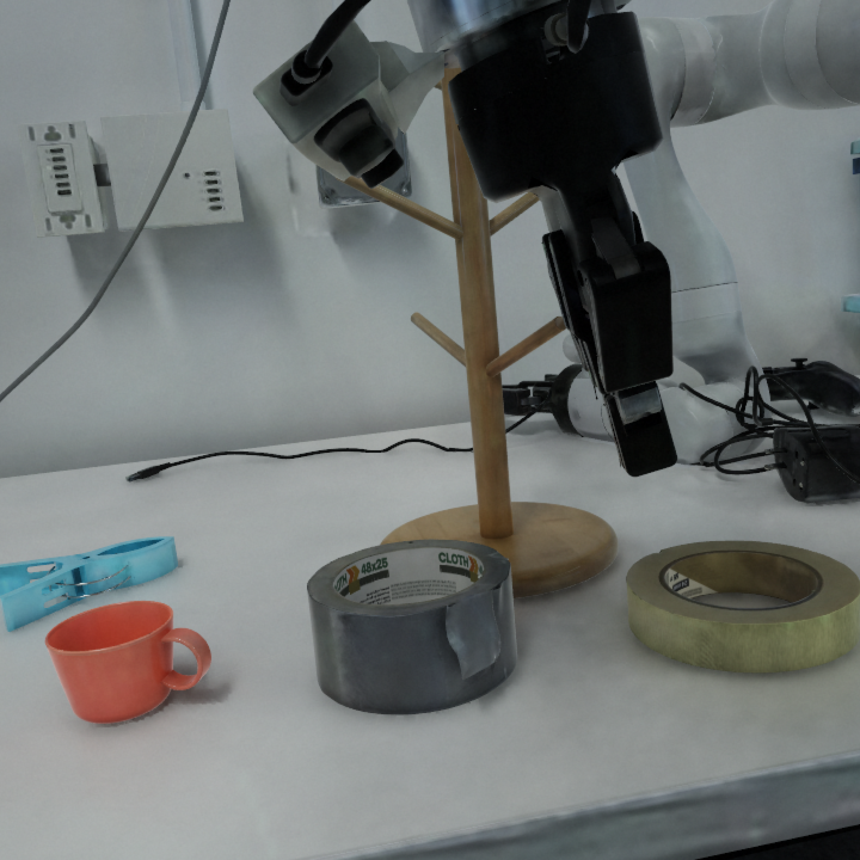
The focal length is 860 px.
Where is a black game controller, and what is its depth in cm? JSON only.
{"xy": [846, 388], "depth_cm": 89.1}
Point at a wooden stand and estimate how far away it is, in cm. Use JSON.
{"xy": [532, 542], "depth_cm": 56.1}
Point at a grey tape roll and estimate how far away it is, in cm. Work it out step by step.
Pixel: (424, 637)
Endpoints: (313, 638), (514, 615)
Apparent span = sqrt((514 - 313)**2 + (638 - 615)**2) = 202 px
Real span ~ 9.7 cm
Depth = focal length * real span / apparent span = 860 * 9.7 / 202 = 41.3 cm
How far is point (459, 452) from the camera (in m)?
0.907
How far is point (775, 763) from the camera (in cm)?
33.1
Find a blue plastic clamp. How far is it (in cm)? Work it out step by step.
Pixel: (90, 567)
Endpoints: (0, 598), (176, 566)
Apparent span = sqrt((176 - 0)**2 + (598 - 566)**2) = 179 px
Real span ~ 11.8 cm
Depth = focal length * real span / apparent span = 860 * 11.8 / 179 = 56.7 cm
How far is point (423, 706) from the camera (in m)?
0.389
